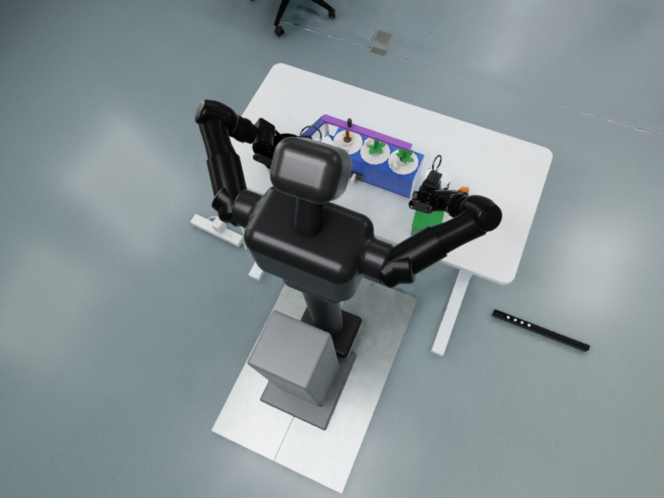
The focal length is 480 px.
<question>Depth estimate for the blue box at x=405, y=184, please. A rough figure will do.</question>
<answer>6 feet</answer>
<question>Report the depth value at the black power bar at x=502, y=317. A rough figure will do.</question>
<answer>7 feet</answer>
<question>Does the green plant at x=380, y=150 fall at a range of less than 4 feet from the camera? Yes or no?</question>
<answer>no</answer>
<question>Would you say the power strip at x=220, y=233 lies more than 5 feet from where the camera is? Yes or no?</question>
<answer>yes</answer>
